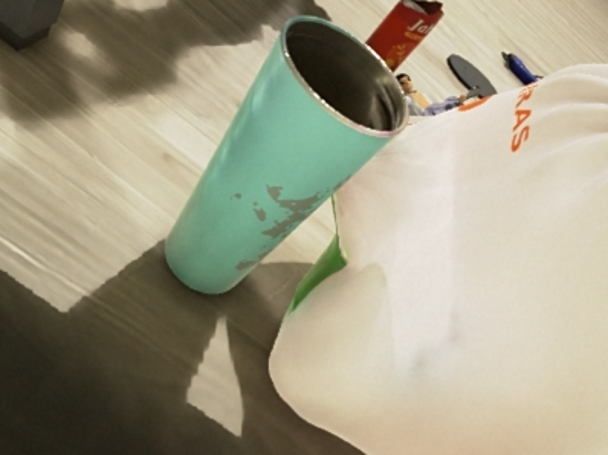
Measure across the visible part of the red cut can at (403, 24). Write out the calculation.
Physical span ≈ 5.6 cm
Opposite edges: (389, 12), (421, 41)
Span in pixels = √((421 - 389)² + (41 - 12)²) = 43 px
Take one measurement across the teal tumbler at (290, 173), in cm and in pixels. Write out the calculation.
Physical span ≈ 20.9 cm
Opposite edges: (225, 291), (363, 42)
Span in pixels = √((363 - 225)² + (291 - 42)²) = 285 px
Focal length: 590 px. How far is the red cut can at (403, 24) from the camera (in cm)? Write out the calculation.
Depth = focal length · physical span / span in pixels = 590 · 5.6 / 43 = 76.8 cm
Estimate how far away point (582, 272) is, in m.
0.32
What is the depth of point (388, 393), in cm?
36.4
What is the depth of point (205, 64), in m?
0.62
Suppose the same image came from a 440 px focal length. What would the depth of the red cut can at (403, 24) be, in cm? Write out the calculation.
Depth = focal length · physical span / span in pixels = 440 · 5.6 / 43 = 57.3 cm
